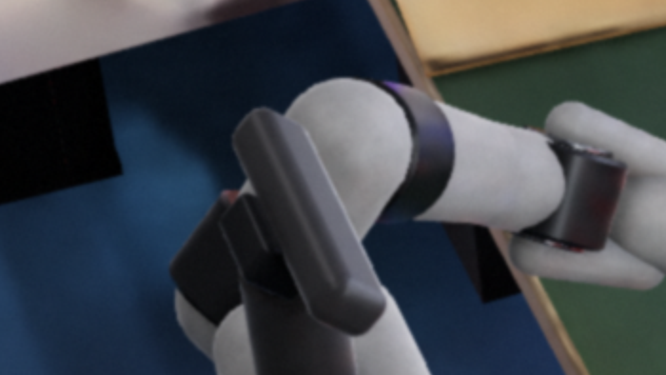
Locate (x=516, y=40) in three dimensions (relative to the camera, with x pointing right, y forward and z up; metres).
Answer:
(0.149, 3.642, 0.119)

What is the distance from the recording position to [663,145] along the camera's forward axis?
9.800 ft

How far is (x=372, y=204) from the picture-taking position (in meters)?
2.739

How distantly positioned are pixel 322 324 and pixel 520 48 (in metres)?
1.078

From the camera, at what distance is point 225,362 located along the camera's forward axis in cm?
269.0

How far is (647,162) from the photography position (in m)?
2.978

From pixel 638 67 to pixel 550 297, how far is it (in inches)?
11.09

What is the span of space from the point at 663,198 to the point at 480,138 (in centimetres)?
17.9

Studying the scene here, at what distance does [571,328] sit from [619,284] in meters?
0.385

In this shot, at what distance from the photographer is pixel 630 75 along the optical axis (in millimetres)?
3601

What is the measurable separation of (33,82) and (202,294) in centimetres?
205.8

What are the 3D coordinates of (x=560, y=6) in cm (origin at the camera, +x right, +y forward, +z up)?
(18.6, 367.0, 14.8)

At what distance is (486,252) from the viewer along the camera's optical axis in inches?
181.31

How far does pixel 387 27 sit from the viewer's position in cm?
371.3

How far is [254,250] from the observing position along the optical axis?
254.8cm

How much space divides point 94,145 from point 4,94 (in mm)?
129

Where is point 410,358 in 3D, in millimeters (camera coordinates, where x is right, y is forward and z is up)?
(46, 2661, -102)

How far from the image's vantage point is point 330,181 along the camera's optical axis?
2.594 m
